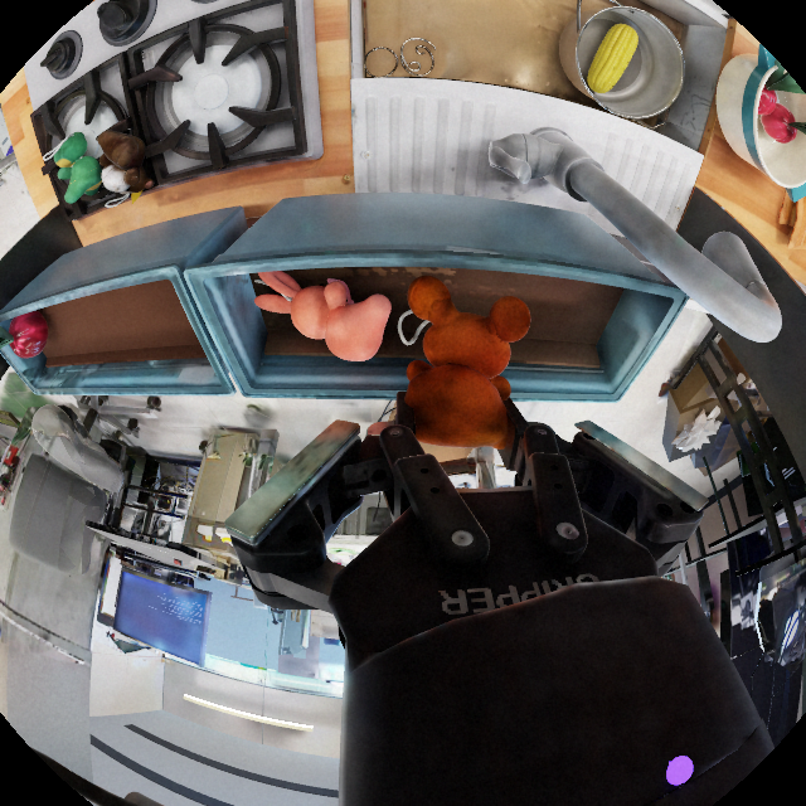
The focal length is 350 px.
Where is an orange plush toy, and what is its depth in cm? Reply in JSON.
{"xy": [467, 367], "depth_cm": 14.1}
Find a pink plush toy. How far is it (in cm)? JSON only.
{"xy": [321, 314], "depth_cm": 18.3}
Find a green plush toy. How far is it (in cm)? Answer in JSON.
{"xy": [85, 176], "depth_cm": 16.0}
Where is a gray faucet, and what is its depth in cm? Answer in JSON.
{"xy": [578, 155], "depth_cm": 16.9}
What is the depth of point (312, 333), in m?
0.191
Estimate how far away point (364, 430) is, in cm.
164.2
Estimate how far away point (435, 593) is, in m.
0.065
